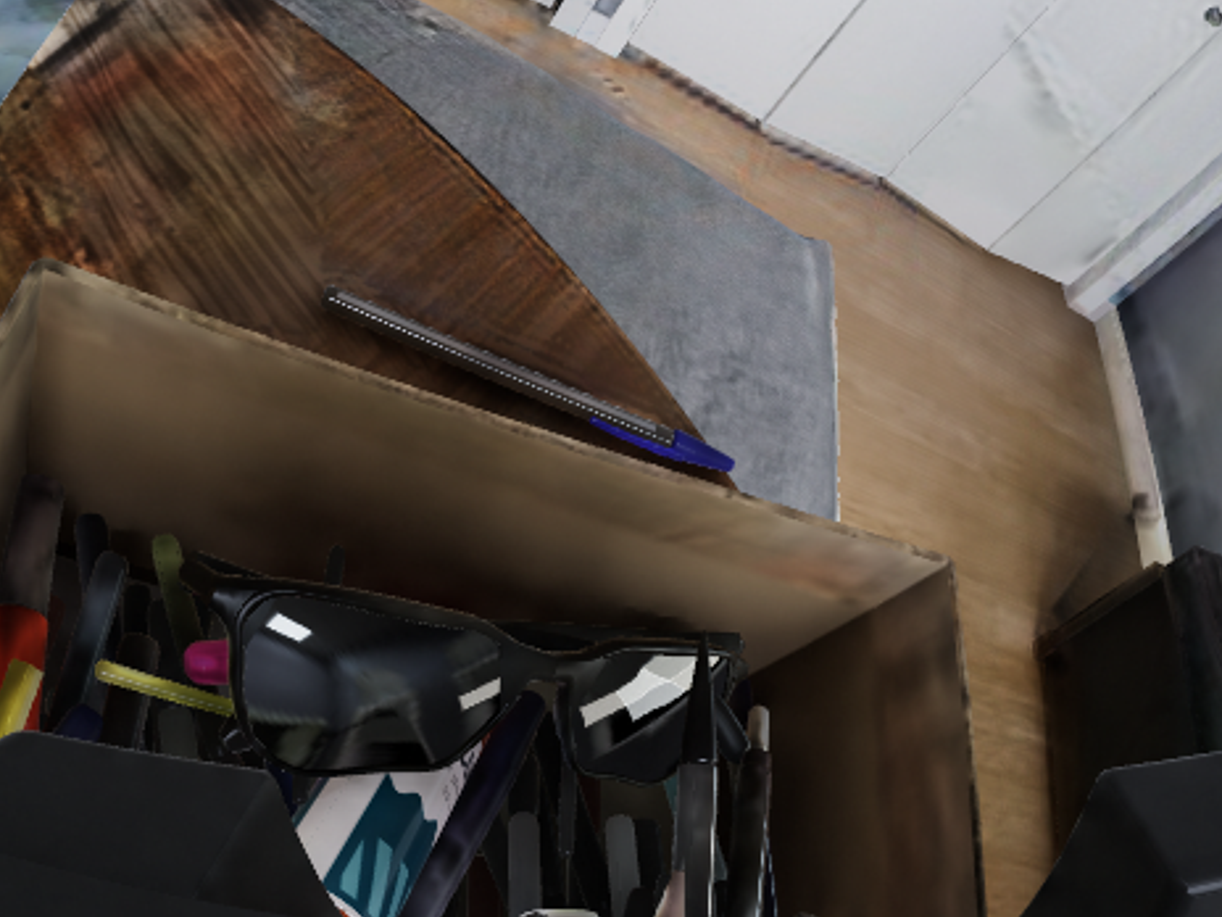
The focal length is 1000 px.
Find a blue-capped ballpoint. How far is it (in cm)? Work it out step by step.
Location: (609, 415)
Edges: (323, 295), (671, 443)
Size in pixels = sqrt((671 - 323)^2 + (443 - 295)^2) = 378 px
Physical size ≈ 12.2 cm
Distance = focal length * physical size / size in pixels = 1000 * 12.2 / 378 = 32.3 cm
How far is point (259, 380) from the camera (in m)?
0.165
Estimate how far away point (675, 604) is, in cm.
23.0
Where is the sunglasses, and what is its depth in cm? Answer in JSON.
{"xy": [351, 702], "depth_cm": 16.5}
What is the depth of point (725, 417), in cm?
108.2
